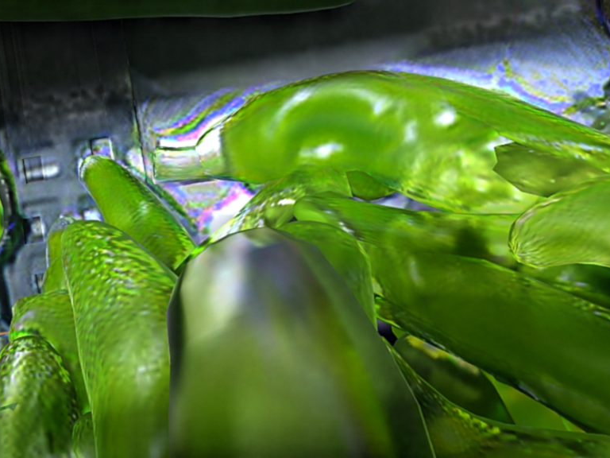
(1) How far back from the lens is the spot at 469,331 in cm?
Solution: It's roughly 20.1 cm from the lens.
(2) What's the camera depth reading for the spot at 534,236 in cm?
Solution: About 15.1 cm.
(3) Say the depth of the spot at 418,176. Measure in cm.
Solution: Its depth is about 24.0 cm.
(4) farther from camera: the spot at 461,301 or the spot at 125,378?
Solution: The spot at 461,301.
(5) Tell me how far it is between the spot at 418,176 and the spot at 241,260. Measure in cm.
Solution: Best guess: 14.4 cm.
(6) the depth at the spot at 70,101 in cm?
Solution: About 28.0 cm.
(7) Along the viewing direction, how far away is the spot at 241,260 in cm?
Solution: Approximately 10.6 cm.
